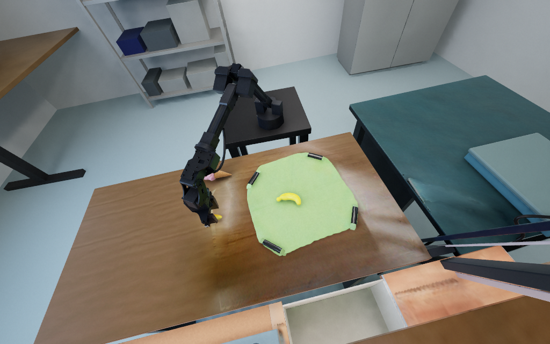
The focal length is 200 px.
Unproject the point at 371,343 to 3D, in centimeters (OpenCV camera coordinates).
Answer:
(16.4, 29.1, 34.4)

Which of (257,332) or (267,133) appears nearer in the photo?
(257,332)

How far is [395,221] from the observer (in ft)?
1.780

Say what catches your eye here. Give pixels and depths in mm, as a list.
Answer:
- green cloth (317, 186): 626 mm

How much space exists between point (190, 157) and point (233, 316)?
1.529 m

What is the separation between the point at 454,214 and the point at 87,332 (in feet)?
3.073

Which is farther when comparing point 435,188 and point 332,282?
point 435,188

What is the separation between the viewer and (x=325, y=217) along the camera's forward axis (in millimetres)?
565

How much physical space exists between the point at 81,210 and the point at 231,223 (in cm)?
167.2

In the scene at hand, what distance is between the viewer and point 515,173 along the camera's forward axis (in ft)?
1.781

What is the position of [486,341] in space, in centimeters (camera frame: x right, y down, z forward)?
(34.6, 27.8, 33.2)

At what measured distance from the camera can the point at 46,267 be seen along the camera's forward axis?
131.4cm

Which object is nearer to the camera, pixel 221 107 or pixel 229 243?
pixel 221 107

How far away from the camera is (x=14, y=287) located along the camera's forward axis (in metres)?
1.258

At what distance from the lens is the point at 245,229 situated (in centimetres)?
56.9

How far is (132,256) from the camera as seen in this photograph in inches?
21.83

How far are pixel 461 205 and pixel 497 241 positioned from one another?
10.4cm

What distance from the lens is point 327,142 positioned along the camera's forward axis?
0.736 meters
